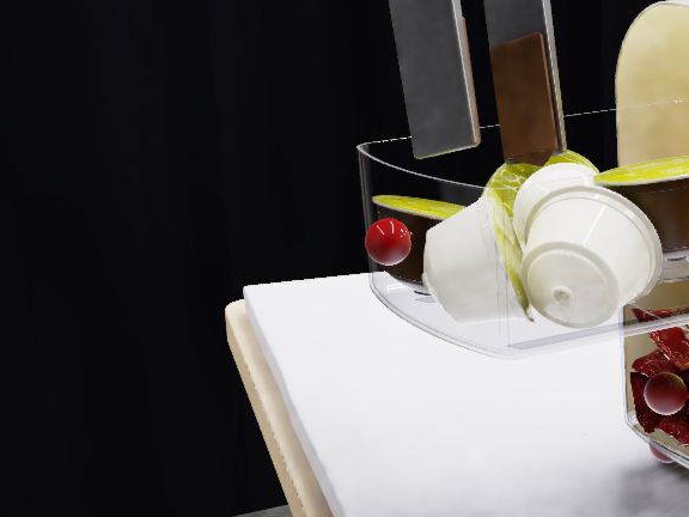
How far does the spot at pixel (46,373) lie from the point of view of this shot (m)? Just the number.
2.01
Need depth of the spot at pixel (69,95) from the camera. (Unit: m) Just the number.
1.94
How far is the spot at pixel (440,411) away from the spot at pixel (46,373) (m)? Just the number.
1.32
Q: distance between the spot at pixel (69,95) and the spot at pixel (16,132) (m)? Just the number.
0.09
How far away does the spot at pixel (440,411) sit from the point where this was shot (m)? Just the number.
0.77
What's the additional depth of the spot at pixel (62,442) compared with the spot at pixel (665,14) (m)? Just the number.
1.39
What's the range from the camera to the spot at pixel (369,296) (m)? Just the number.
1.00
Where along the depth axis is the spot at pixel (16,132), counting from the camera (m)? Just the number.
1.97
